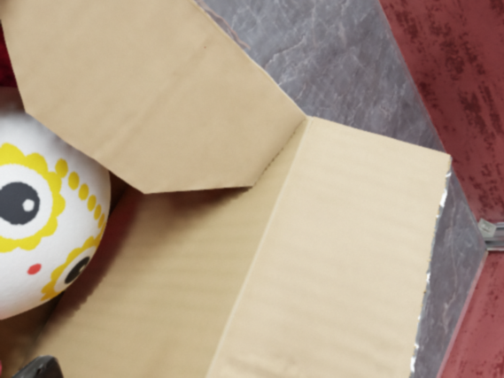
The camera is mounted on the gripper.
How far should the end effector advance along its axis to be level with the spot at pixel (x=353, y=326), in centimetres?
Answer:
About 5.7 cm.
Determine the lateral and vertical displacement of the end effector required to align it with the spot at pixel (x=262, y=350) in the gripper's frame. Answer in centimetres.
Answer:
Move the gripper 1.2 cm left and 5.1 cm down.
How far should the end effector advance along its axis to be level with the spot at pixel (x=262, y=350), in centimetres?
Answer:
About 4.9 cm.
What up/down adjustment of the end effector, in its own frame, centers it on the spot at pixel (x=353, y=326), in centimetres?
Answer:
You'd move 4.8 cm down.
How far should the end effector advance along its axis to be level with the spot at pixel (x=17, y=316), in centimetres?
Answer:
About 12.1 cm.
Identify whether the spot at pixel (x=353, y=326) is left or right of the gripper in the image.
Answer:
Hmm, right.
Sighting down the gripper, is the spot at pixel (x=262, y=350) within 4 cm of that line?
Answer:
No.
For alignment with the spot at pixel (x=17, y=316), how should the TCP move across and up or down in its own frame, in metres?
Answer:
The in-plane displacement from the gripper axis to the spot at pixel (x=17, y=316) amounts to 0.149 m left and 0.117 m down.
